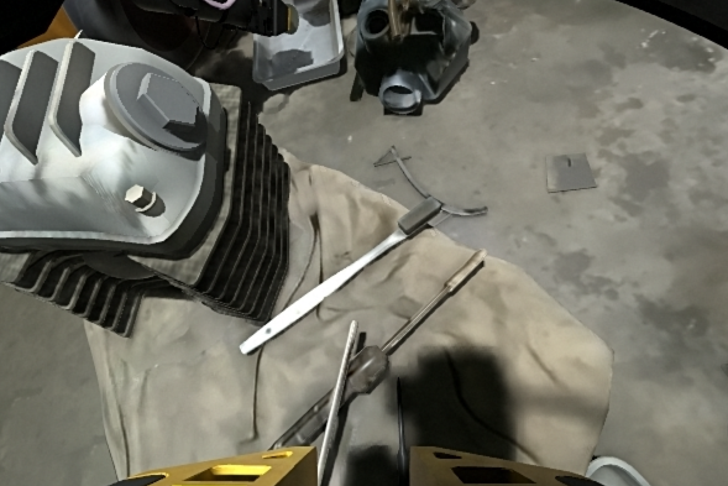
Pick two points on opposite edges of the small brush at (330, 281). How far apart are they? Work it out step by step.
True span ≈ 15.9 cm
Edges: (241, 349), (438, 201)
Apparent span = sqrt((438 - 241)^2 + (349 - 201)^2) = 246 px
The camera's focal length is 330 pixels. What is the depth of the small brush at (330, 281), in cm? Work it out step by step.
Distance = focal length * true span / apparent span = 330 * 15.9 / 246 = 21.3 cm
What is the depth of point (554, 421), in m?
0.170
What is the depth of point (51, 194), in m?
0.140
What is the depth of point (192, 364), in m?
0.218
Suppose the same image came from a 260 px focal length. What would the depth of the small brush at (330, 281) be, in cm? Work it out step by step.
Distance = focal length * true span / apparent span = 260 * 15.9 / 246 = 16.8 cm
